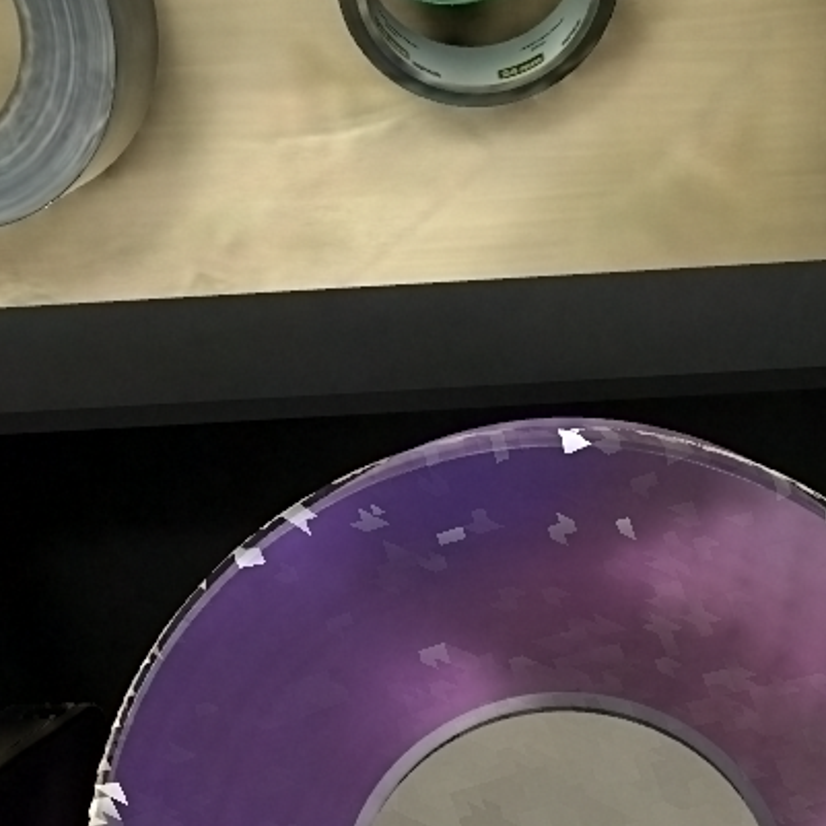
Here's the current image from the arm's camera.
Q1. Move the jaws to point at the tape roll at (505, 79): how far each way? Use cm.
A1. Needs 3 centimetres to the left and 13 centimetres up to point at the tape roll at (505, 79).

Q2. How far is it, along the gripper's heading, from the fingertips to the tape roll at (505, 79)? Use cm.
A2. It's 35 centimetres.

